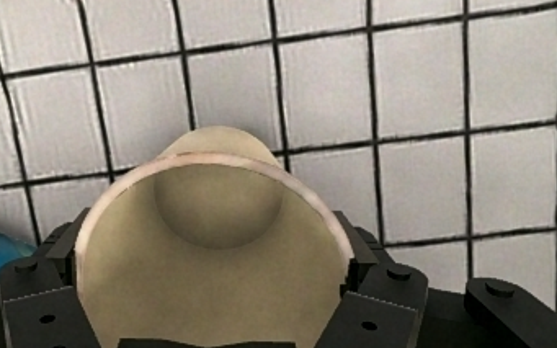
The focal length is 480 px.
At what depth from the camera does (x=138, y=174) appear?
0.109 meters

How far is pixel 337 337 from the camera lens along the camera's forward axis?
0.080 m

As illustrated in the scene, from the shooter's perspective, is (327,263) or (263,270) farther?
(263,270)

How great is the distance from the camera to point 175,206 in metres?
0.195

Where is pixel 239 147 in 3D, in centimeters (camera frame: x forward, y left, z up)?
(13.5, 1.2, 0.7)

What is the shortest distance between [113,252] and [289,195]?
2.76 inches

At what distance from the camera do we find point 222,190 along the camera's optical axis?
195 mm

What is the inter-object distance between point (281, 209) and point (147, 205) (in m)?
0.053

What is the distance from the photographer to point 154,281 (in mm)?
164

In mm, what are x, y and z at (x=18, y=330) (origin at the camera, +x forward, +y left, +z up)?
(73, 41, -25)

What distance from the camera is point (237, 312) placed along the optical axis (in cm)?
16.5

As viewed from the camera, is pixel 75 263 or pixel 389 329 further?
pixel 75 263

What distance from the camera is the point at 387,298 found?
10.2cm

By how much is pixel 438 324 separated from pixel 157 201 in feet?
0.394

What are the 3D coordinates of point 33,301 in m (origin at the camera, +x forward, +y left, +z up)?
(0.081, 0.043, -0.023)

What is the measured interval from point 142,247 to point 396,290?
0.095m

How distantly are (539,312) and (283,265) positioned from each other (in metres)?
0.086

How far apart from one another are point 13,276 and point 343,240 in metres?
0.075

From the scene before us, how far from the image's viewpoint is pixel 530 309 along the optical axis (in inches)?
4.05

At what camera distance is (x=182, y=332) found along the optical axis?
154 mm

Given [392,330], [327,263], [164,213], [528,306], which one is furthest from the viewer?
[164,213]

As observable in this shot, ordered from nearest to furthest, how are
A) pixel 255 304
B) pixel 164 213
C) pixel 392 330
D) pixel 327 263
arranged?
pixel 392 330, pixel 327 263, pixel 255 304, pixel 164 213

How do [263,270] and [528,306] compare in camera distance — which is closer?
[528,306]
